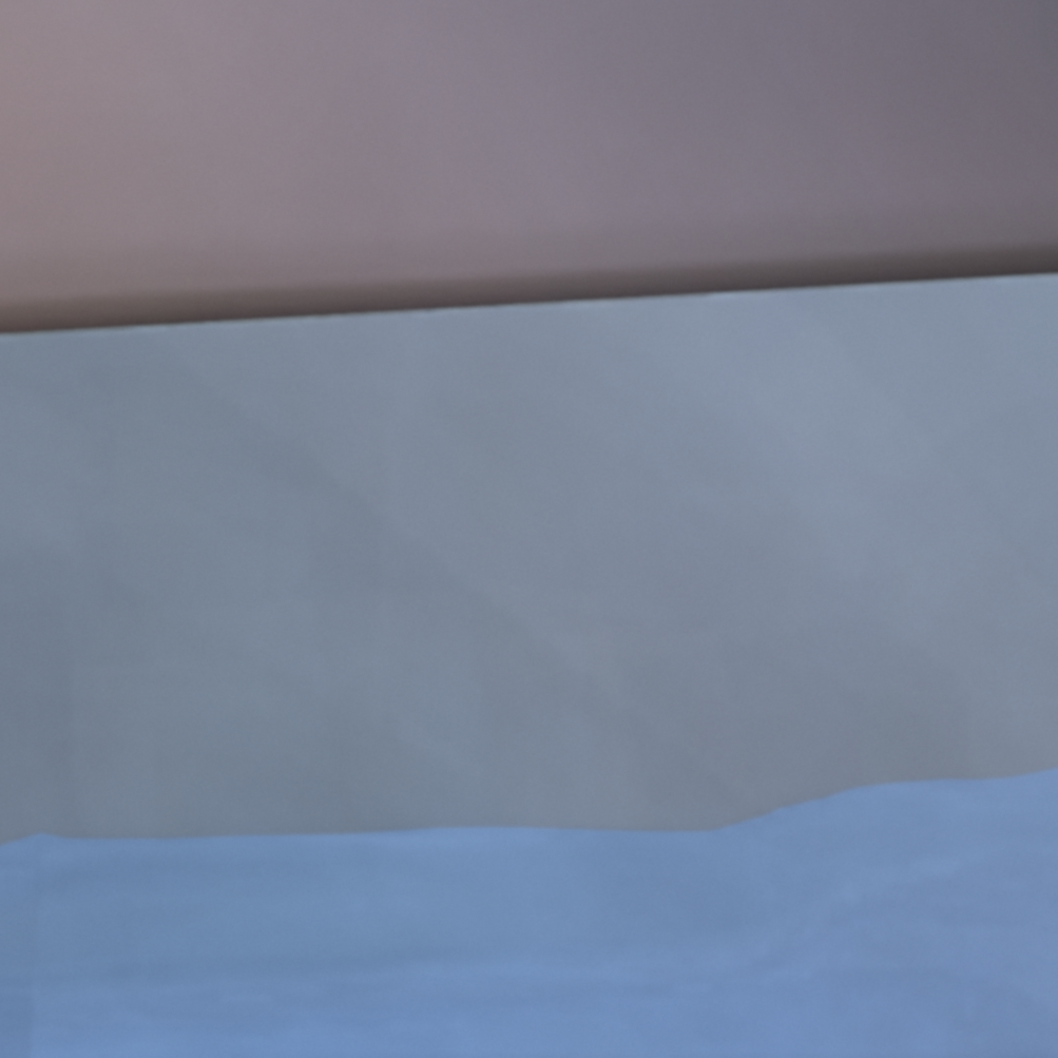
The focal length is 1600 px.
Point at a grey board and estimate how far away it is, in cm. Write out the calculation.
Position in the image: (148, 645)
Edges: (499, 304), (529, 828)
Size in pixels = √((529 − 499)² + (828 − 304)²) = 525 px
Actual size ≈ 7.4 cm
Distance from the camera = focal length × actual size / size in pixels = 1600 × 7.4 / 525 = 22.6 cm
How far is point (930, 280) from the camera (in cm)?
24.4
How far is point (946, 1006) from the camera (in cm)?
23.1
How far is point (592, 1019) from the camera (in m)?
0.22
